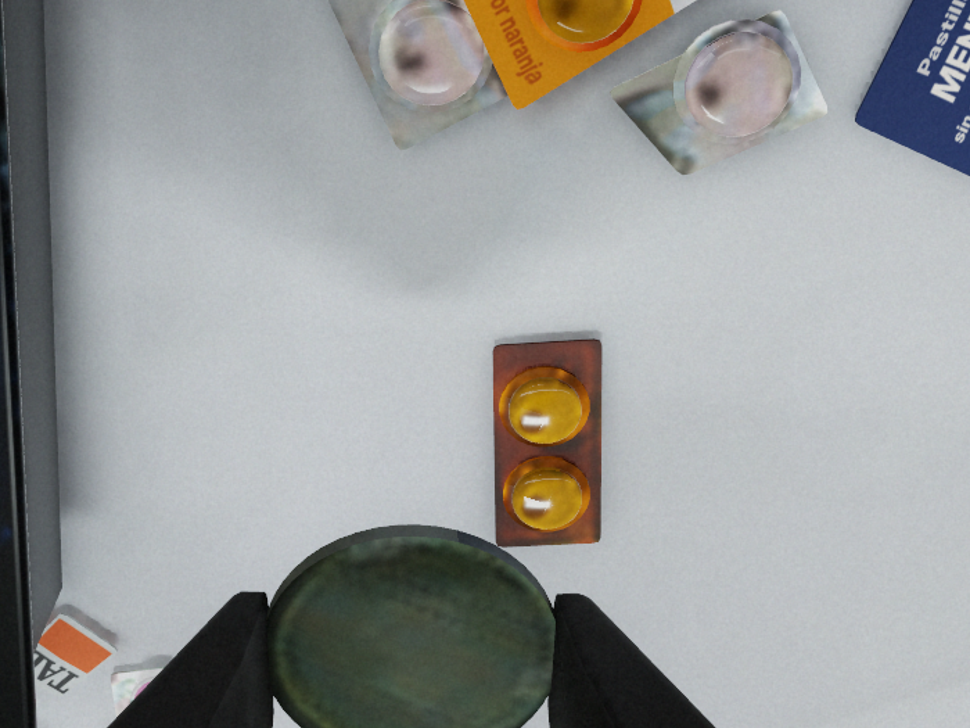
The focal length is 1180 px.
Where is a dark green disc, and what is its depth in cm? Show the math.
Position in the image: (372, 641)
Endpoints: (267, 644), (553, 644)
Span in pixels = 553 - 267 = 286 px
Actual span ≈ 2.7 cm
Depth = focal length · actual span / span in pixels = 1180 · 2.7 / 286 = 11.1 cm
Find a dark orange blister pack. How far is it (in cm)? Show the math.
Position in the image: (553, 406)
Endpoints: (493, 443), (601, 442)
Span in pixels = √((601 - 493)² + (443 - 442)²) = 108 px
Actual span ≈ 1.4 cm
Depth = focal length · actual span / span in pixels = 1180 · 1.4 / 108 = 15.3 cm
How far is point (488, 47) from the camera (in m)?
0.13
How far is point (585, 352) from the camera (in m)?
0.15
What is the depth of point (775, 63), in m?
0.13
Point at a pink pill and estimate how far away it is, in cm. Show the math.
Position in the image: (762, 64)
Endpoints: (640, 129), (803, 55)
Span in pixels = √((803 - 640)² + (129 - 55)²) = 179 px
Actual span ≈ 2.0 cm
Depth = focal length · actual span / span in pixels = 1180 · 2.0 / 179 = 13.2 cm
